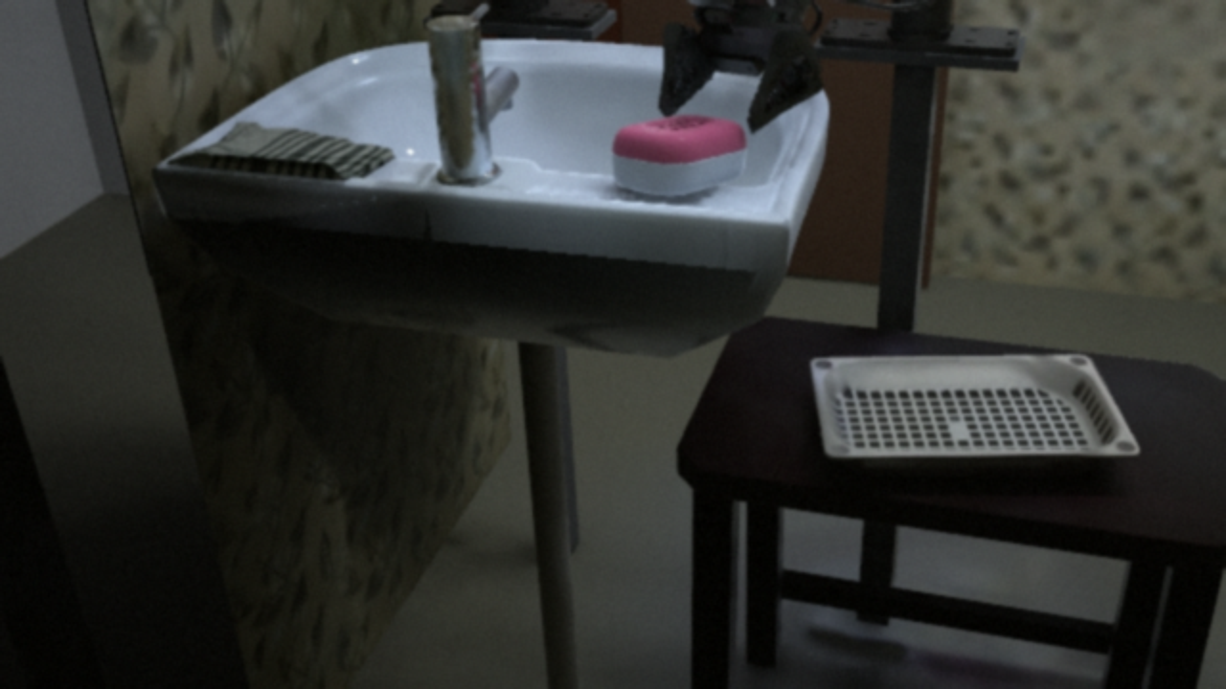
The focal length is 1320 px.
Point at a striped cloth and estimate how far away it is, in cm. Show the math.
Location: (265, 142)
Endpoints: (211, 143), (392, 160)
Span in the image = sqrt((392 - 211)^2 + (160 - 143)^2) = 182 px
Physical span ≈ 16.8 cm
Distance from the camera = focal length * physical span / span in the image = 1320 * 16.8 / 182 = 121.8 cm
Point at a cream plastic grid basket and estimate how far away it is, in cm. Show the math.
Location: (1025, 427)
Endpoints: (817, 417), (1120, 414)
Span in the image = sqrt((1120 - 817)^2 + (417 - 414)^2) = 303 px
Physical span ≈ 27.8 cm
Distance from the camera = focal length * physical span / span in the image = 1320 * 27.8 / 303 = 121.1 cm
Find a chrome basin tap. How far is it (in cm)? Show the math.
Location: (468, 148)
Endpoints: (435, 103), (486, 99)
Span in the image = sqrt((486 - 435)^2 + (103 - 99)^2) = 51 px
Physical span ≈ 4.1 cm
Distance from the camera = focal length * physical span / span in the image = 1320 * 4.1 / 51 = 106.1 cm
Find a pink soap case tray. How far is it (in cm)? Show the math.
Location: (635, 140)
Endpoints: (615, 139), (746, 139)
Span in the image = 746 - 615 = 131 px
Physical span ≈ 11.4 cm
Distance from the camera = focal length * physical span / span in the image = 1320 * 11.4 / 131 = 114.9 cm
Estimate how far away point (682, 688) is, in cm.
167.7
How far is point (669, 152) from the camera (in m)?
1.04
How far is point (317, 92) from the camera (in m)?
1.33
